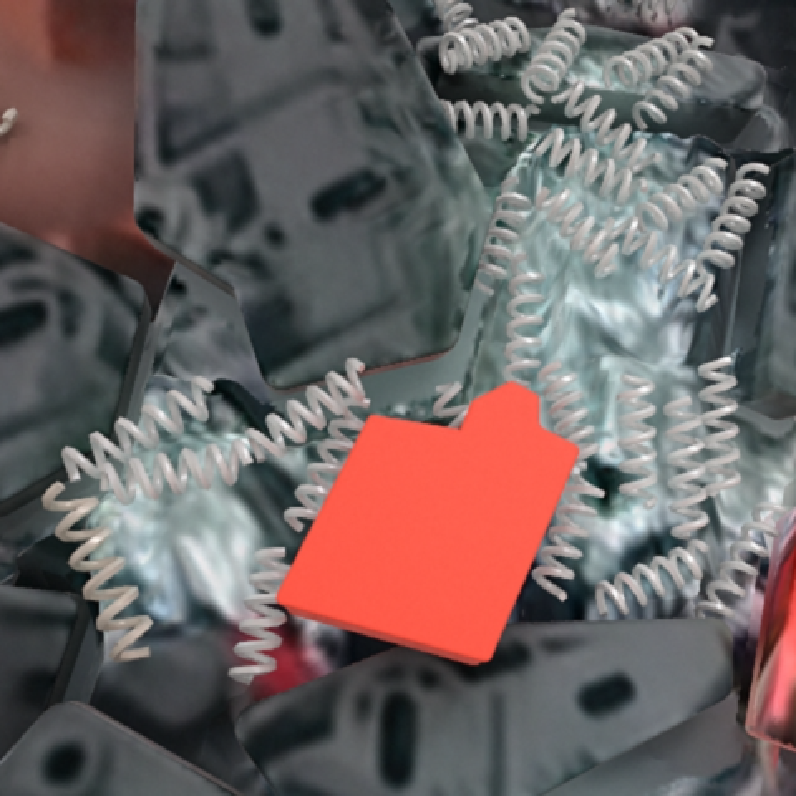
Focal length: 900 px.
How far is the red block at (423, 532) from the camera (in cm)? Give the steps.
Actual size ≈ 3.7 cm
Edges: (378, 638), (483, 394)
Apparent size = √((483 - 378)² + (638 - 394)²) = 266 px
Depth = focal length · actual size / apparent size = 900 · 3.7 / 266 = 12.5 cm
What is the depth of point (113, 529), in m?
0.127
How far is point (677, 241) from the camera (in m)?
0.162
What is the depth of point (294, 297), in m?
0.138
